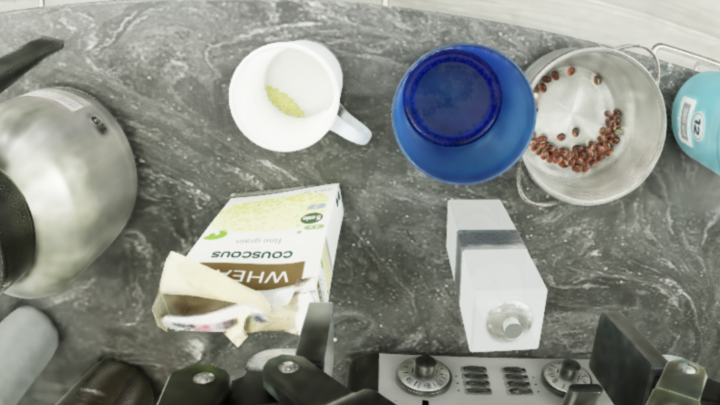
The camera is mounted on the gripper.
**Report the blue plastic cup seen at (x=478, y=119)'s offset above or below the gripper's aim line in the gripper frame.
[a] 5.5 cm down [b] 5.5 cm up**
[b] 5.5 cm up

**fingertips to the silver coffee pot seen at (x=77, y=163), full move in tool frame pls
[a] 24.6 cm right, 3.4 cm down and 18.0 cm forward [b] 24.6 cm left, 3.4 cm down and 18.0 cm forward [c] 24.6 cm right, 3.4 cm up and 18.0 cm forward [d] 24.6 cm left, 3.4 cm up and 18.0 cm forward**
[d] 24.6 cm left, 3.4 cm up and 18.0 cm forward

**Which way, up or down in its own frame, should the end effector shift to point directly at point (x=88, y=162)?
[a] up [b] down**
[a] up

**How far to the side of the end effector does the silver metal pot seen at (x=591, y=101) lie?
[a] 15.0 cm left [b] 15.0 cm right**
[b] 15.0 cm right

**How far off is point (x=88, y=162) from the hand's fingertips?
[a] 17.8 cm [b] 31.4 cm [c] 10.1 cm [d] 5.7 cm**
[b] 31.4 cm

